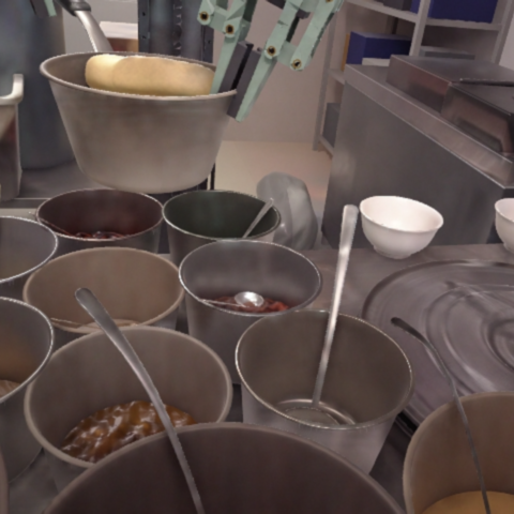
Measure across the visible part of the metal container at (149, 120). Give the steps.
Physical span ≈ 13.9 cm
Edge pixels: (39, 66), (217, 154)
Apparent span = sqrt((217 - 39)^2 + (154 - 66)^2) = 199 px
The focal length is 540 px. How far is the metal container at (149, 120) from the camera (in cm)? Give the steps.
Depth = focal length * physical span / apparent span = 540 * 13.9 / 199 = 37.7 cm
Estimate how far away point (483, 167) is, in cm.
131.1
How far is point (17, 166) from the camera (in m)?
1.385
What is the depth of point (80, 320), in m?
0.541
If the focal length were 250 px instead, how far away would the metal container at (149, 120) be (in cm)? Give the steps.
Depth = focal length * physical span / apparent span = 250 * 13.9 / 199 = 17.5 cm
